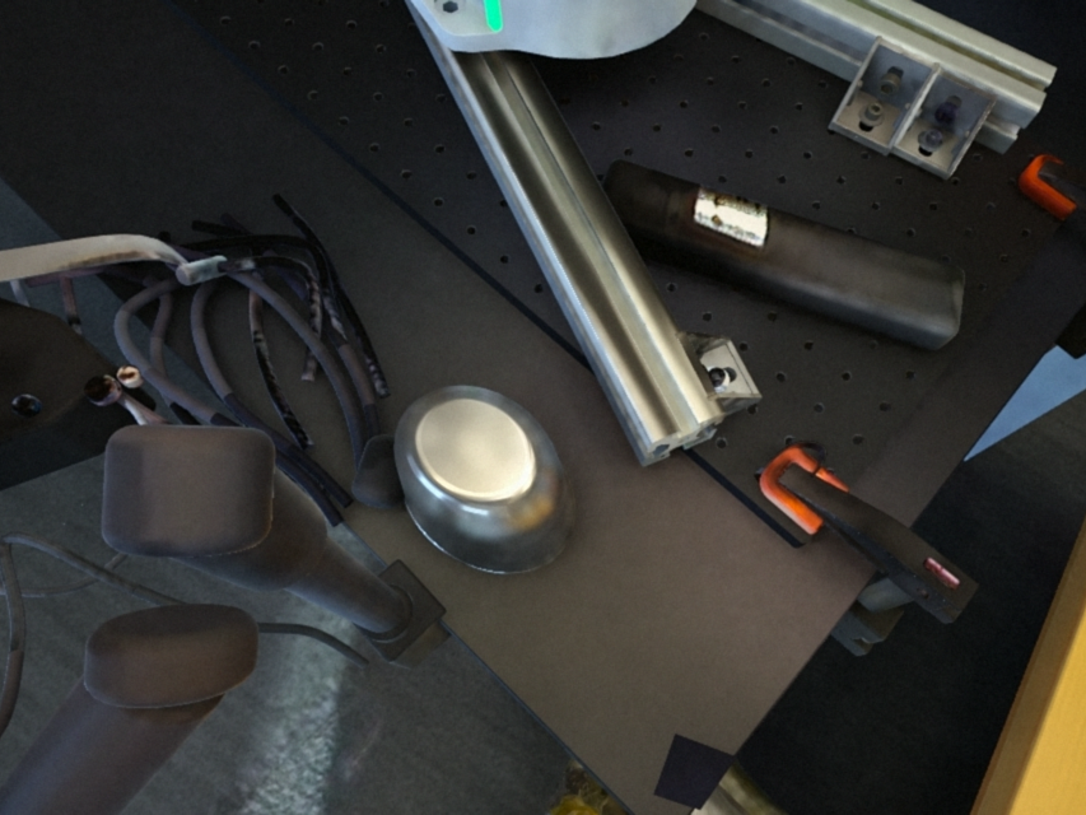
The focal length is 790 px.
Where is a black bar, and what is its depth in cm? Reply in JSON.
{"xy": [782, 268], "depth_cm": 40.6}
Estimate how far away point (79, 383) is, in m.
0.376
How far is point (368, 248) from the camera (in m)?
0.432
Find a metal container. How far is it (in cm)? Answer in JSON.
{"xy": [500, 494], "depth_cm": 32.9}
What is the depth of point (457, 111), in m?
0.456
